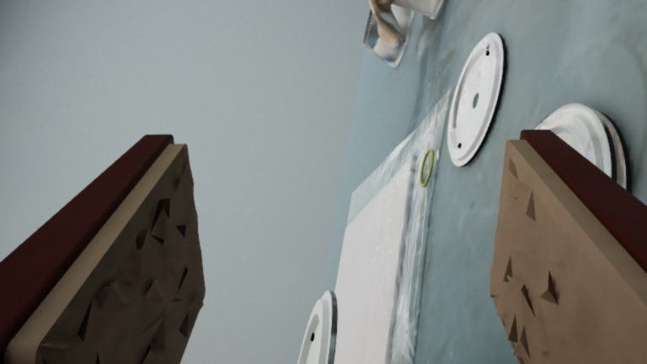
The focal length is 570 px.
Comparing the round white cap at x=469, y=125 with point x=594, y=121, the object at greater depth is the round white cap at x=469, y=125.
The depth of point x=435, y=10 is 57.5 centimetres.
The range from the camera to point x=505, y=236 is 6.8 centimetres.
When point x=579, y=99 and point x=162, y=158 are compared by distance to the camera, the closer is point x=162, y=158.
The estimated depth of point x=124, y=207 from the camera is 5.3 centimetres.
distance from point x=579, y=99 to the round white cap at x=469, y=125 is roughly 14.1 centimetres
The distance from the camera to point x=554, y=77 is 28.7 centimetres.
